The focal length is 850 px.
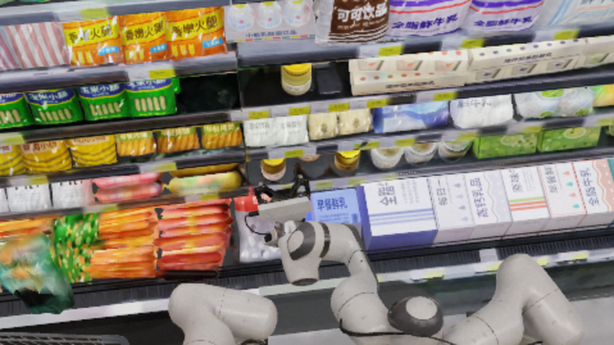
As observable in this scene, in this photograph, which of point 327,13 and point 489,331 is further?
point 489,331

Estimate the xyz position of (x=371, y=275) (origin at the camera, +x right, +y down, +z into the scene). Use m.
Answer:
(0.155, 0.249, 2.073)

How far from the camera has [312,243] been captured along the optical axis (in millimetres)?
2123

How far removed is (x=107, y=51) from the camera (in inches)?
69.05

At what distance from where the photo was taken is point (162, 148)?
218.3 centimetres

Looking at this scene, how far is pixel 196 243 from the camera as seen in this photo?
2.521 meters

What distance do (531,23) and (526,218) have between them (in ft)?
2.987

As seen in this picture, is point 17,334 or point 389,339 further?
point 17,334

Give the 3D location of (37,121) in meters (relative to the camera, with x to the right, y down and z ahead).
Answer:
(-0.615, -0.117, 1.949)

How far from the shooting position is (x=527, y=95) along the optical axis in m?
2.206

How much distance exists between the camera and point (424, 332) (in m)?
1.841

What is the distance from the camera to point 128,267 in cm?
252.6

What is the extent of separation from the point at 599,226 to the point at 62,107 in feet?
5.539

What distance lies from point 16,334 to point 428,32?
1.295m

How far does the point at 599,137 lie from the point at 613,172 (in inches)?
8.95

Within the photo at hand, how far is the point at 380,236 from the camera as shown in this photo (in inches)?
99.18

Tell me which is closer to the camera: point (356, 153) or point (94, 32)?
point (94, 32)

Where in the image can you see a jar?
(276,171)
